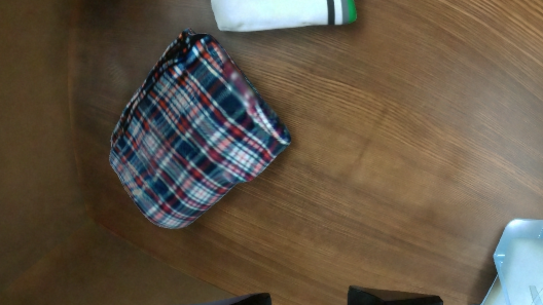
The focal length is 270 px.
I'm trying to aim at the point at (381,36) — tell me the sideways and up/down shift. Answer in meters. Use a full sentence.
Lining up the fingers on the point at (381,36) means moving them 0.072m right and 0.204m up.
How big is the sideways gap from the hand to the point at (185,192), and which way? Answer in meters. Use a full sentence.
To be in line with the point at (185,192), the fingertips should slide 0.146m left.
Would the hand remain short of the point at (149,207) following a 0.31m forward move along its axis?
Nope.
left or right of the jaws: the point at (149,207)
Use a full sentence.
From the hand's current position, the point at (149,207) is to the left.
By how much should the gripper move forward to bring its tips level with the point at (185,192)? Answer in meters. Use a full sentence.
The gripper's remaining advance to be level with the point at (185,192) is 0.165m.
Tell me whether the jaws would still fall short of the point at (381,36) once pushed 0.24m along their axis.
Nope.
